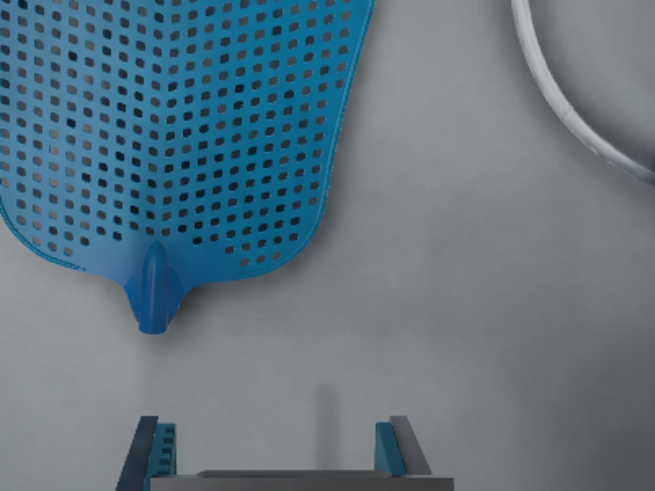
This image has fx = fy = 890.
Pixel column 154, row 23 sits 23 cm from the camera.
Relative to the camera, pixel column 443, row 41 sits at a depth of 24 cm.
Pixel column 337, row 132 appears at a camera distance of 24 cm.
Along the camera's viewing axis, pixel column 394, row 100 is 24 cm out.
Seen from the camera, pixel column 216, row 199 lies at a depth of 24 cm.
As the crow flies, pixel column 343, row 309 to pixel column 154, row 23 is 10 cm.
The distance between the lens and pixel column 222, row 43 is 23 cm.
